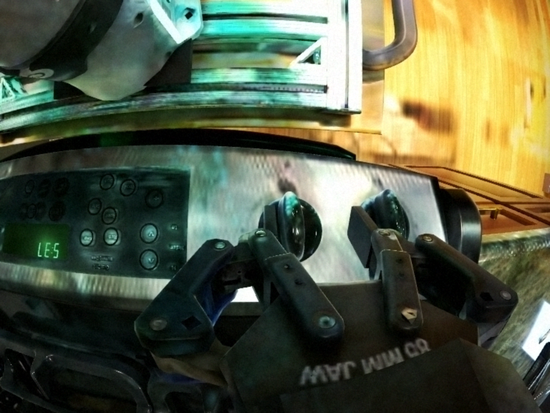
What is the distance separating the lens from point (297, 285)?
85mm

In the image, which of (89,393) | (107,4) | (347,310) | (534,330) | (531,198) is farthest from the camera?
(531,198)

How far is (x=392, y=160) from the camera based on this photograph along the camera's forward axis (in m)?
1.102

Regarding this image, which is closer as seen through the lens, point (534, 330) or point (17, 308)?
point (17, 308)

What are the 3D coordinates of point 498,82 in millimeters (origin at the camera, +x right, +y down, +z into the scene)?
(1159, -644, 1017)

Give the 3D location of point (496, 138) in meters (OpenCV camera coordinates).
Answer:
(1.147, -0.350, 1.097)

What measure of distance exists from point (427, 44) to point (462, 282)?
4.266 ft

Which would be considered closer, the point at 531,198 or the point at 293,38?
the point at 293,38

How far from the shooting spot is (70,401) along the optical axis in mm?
229

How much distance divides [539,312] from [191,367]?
0.429 meters

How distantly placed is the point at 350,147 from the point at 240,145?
0.825m

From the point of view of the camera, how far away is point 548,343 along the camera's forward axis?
26.2cm

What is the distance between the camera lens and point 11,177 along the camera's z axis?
0.203 metres

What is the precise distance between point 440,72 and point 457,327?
1325mm

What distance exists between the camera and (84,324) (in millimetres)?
194

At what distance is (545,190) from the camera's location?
116.2 centimetres

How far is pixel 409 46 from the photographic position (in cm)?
24.9

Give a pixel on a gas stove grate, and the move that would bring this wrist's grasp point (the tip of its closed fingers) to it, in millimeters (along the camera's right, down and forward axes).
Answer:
[74,359], offset (-200, 129, 5)
